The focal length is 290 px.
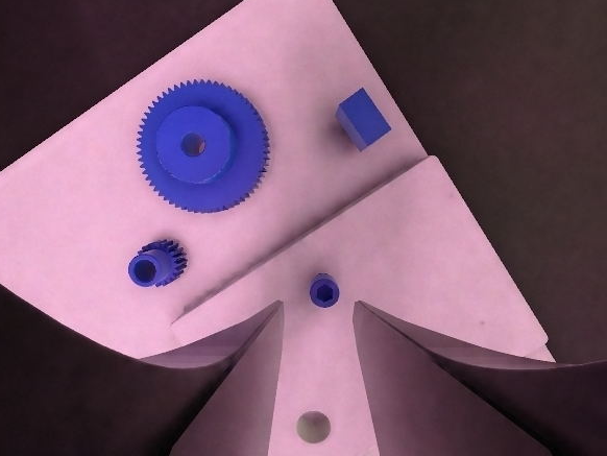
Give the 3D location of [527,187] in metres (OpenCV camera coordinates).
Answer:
(0.119, -0.022, 0.151)

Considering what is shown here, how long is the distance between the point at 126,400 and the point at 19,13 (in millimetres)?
220

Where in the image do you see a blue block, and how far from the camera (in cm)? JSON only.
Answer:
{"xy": [369, 120], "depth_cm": 11.6}

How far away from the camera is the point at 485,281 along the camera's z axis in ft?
0.448

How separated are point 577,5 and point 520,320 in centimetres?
16.0

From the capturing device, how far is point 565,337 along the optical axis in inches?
6.34

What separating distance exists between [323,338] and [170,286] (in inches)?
3.29

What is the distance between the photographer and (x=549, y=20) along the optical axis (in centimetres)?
14.0

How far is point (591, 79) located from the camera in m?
0.144

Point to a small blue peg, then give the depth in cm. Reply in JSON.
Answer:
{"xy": [328, 287], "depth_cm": 12.8}

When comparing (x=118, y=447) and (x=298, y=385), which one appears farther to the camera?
(x=298, y=385)

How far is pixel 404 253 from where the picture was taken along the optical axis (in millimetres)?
136

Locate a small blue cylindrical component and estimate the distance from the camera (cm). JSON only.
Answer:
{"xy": [163, 270], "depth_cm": 13.4}

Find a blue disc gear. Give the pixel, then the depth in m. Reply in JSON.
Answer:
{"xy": [237, 173], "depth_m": 0.136}

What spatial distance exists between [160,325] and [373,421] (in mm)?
118

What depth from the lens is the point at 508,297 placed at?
13.7cm

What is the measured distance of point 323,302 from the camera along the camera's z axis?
0.408ft

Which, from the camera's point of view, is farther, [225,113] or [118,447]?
[225,113]

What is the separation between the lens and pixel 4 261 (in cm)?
15.4

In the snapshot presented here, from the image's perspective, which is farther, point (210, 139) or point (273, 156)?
point (273, 156)

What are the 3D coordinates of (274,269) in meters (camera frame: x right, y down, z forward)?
(-0.013, 0.019, 0.138)
